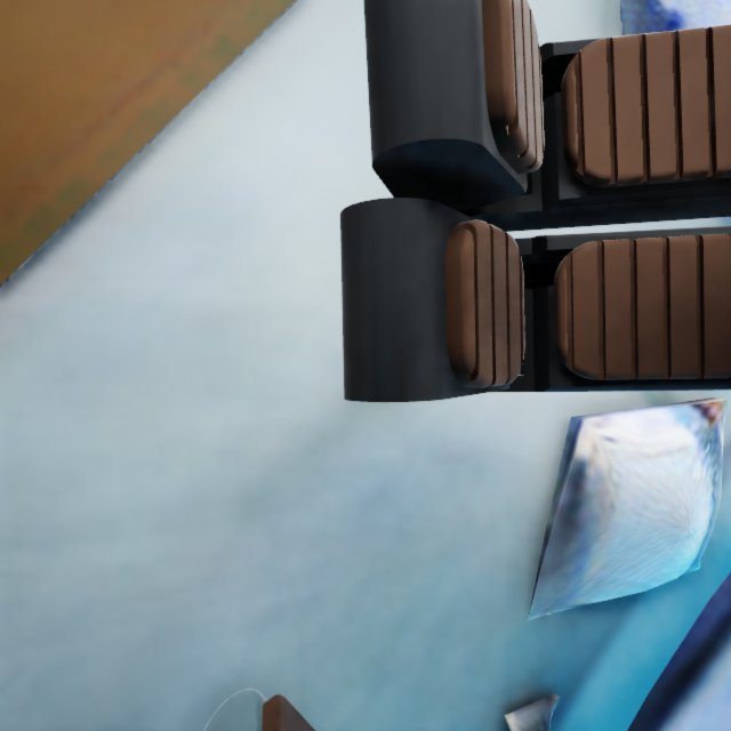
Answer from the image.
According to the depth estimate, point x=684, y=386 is 67 millimeters from the camera.
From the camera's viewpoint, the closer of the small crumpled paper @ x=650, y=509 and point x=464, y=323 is point x=464, y=323.
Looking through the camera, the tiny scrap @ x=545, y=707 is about 151 millimeters away.
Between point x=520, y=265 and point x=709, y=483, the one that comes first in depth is point x=520, y=265.
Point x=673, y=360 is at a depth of 64 millimeters.
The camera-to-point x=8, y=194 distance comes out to 104 millimeters.
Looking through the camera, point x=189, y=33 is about 113 millimeters away.
